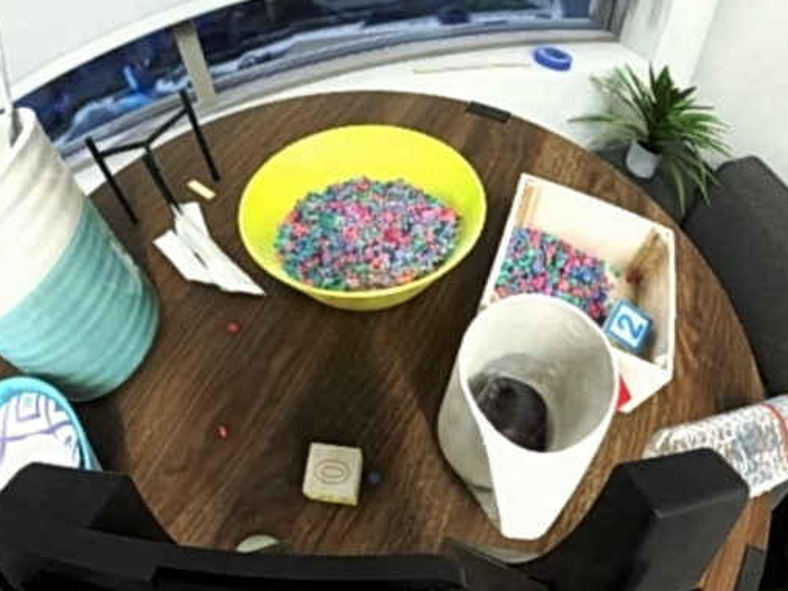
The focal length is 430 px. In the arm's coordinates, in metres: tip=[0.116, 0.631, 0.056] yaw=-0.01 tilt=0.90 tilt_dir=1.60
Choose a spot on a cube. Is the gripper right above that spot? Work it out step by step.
Cube: pixel (322, 472)
Where the gripper would land: (376, 551)
Offset right in the picture ≈ -0.029 m
Offset up in the picture ≈ 0.046 m
Picture right, in the arm's axes = (cos(yaw), sin(yaw)) = (cos(-0.01), sin(-0.01)) = (1.000, -0.010)
Picture up, in the arm's axes = (-sin(yaw), cos(yaw)) = (0.010, 1.000)
Move = offset right × picture right + offset up × picture up = -0.029 × (1.000, -0.010) + 0.046 × (0.010, 1.000) = (-0.029, 0.046) m
Target = tip + move = (0.116, 0.631) + (-0.029, 0.046) = (0.087, 0.677) m
Distance to move = √((-0.029)² + 0.046²) = 0.054 m
Lined up (within 0.02 m)? 0.054 ≥ 0.02, so no
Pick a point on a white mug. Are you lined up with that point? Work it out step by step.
White mug: pixel (574, 380)
Where the gripper would land: (376, 551)
Offset right in the picture ≈ 0.115 m
Offset up in the picture ≈ 0.081 m
Picture right, in the arm's axes = (cos(yaw), sin(yaw)) = (cos(-0.01), sin(-0.01)) = (1.000, -0.010)
Picture up, in the arm's axes = (-sin(yaw), cos(yaw)) = (0.010, 1.000)
Move = offset right × picture right + offset up × picture up = 0.115 × (1.000, -0.010) + 0.081 × (0.010, 1.000) = (0.116, 0.080) m
Target = tip + move = (0.116, 0.631) + (0.116, 0.080) = (0.232, 0.711) m
Distance to move = √(0.116² + 0.080²) = 0.141 m
Lined up (within 0.02 m)? 0.141 ≥ 0.02, so no
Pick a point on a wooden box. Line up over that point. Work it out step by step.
Wooden box: pixel (630, 254)
Where the gripper would land: (376, 551)
Offset right in the picture ≈ 0.219 m
Offset up in the picture ≈ 0.200 m
Picture right, in the arm's axes = (cos(yaw), sin(yaw)) = (cos(-0.01), sin(-0.01)) = (1.000, -0.010)
Picture up, in the arm's axes = (-sin(yaw), cos(yaw)) = (0.010, 1.000)
Move = offset right × picture right + offset up × picture up = 0.219 × (1.000, -0.010) + 0.200 × (0.010, 1.000) = (0.221, 0.198) m
Target = tip + move = (0.116, 0.631) + (0.221, 0.198) = (0.337, 0.829) m
Distance to move = √(0.221² + 0.198²) = 0.297 m
Lined up already (within 0.02 m)? 0.297 ≥ 0.02, so no
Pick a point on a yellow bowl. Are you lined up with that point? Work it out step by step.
Yellow bowl: pixel (409, 164)
Where the gripper would land: (376, 551)
Offset right in the picture ≈ 0.040 m
Offset up in the picture ≈ 0.287 m
Picture right, in the arm's axes = (cos(yaw), sin(yaw)) = (cos(-0.01), sin(-0.01)) = (1.000, -0.010)
Picture up, in the arm's axes = (-sin(yaw), cos(yaw)) = (0.010, 1.000)
Move = offset right × picture right + offset up × picture up = 0.040 × (1.000, -0.010) + 0.287 × (0.010, 1.000) = (0.043, 0.287) m
Target = tip + move = (0.116, 0.631) + (0.043, 0.287) = (0.159, 0.918) m
Distance to move = √(0.043² + 0.287²) = 0.290 m
Lined up (within 0.02 m)? 0.290 ≥ 0.02, so no
